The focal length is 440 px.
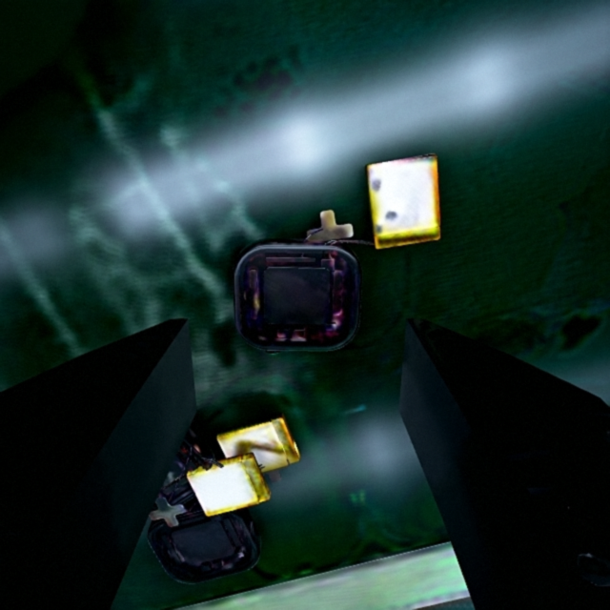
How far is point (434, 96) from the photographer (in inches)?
5.70

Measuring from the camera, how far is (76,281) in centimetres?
16.6

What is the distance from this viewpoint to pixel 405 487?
20.0cm

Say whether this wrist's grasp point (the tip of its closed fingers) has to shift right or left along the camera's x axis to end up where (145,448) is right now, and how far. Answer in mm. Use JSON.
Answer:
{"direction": "left", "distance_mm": 28}

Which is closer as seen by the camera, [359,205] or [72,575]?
[72,575]

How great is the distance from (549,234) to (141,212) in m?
0.148

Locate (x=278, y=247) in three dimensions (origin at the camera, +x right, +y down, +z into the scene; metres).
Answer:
(-0.009, -0.020, 0.151)

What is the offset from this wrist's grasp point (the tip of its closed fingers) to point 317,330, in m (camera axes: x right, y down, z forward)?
(0.007, -0.005, 0.046)

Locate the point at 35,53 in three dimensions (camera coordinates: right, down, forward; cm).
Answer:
(-8.6, -8.0, 14.0)

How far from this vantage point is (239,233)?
16.0cm

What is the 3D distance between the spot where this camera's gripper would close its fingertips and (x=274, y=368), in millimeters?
62

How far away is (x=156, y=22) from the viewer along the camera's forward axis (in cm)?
13.7

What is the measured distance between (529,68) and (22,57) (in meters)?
0.163

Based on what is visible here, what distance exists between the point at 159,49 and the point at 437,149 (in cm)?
9.7

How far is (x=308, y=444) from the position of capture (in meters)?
0.191

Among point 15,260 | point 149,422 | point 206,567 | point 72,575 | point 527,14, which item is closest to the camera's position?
point 72,575

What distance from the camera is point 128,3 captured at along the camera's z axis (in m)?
0.136

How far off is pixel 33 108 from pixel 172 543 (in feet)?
0.609

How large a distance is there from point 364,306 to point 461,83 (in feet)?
0.271

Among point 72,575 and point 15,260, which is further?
point 15,260

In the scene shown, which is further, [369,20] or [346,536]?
[346,536]

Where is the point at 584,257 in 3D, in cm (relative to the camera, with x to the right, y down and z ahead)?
(10.4, -1.8, 16.4)

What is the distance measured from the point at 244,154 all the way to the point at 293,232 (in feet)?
0.103

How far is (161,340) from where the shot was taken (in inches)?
3.87

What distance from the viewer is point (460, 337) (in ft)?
0.327

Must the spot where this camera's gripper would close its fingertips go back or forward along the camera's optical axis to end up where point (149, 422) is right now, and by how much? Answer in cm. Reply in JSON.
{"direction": "back", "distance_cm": 3.4}

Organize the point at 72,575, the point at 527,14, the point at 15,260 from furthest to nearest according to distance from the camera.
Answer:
the point at 15,260
the point at 527,14
the point at 72,575
